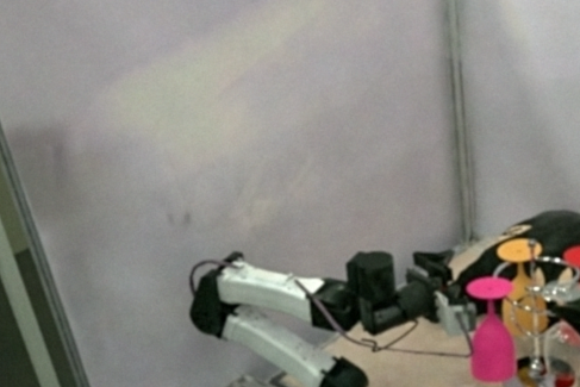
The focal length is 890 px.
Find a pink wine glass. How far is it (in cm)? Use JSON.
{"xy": [496, 347], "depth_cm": 153.2}
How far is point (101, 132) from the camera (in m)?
1.411
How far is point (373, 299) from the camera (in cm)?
135.5
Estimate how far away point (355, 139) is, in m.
1.870
